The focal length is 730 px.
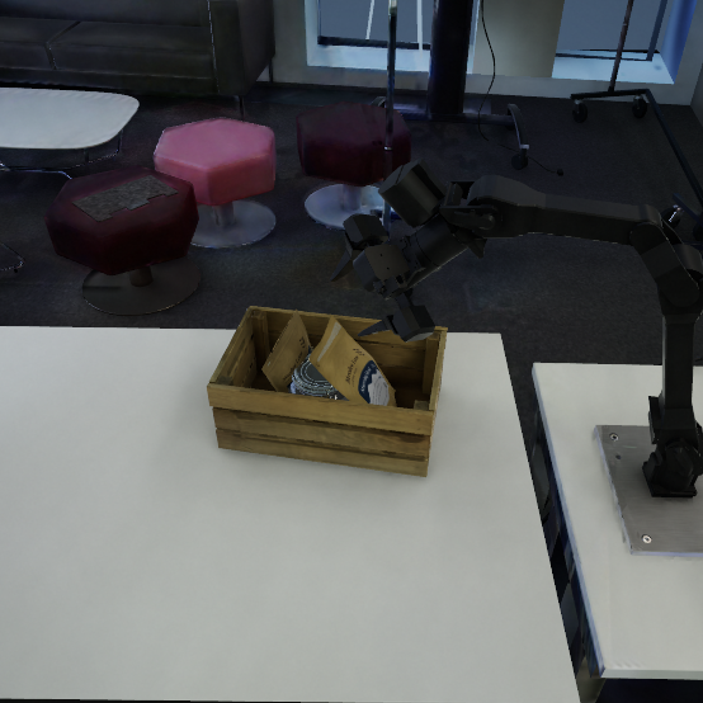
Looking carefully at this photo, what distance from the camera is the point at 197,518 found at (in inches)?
43.56

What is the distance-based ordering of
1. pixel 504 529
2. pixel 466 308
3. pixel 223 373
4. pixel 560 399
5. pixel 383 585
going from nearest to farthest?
pixel 383 585 < pixel 504 529 < pixel 223 373 < pixel 560 399 < pixel 466 308

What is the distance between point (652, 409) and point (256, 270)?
214.0cm

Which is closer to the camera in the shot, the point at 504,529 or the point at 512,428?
the point at 504,529

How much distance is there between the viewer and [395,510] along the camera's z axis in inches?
43.94

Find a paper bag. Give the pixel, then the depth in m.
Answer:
(275,368), 1.183 m

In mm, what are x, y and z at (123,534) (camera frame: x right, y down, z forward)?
(-338, 272, 1084)

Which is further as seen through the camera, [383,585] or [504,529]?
[504,529]

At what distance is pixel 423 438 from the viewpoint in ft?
3.654

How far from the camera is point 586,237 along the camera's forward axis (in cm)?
87.1

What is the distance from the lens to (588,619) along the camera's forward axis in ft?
3.200

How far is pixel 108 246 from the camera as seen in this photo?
248.2cm

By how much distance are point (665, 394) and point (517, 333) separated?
5.501 feet

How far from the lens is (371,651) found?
3.083ft

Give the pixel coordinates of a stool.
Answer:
[124, 244]

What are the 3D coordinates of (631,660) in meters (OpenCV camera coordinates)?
(0.354, 0.391, 0.909)

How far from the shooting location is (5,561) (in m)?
1.049

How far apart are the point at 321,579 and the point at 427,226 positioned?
1.670 feet

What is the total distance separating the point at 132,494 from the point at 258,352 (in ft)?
1.097
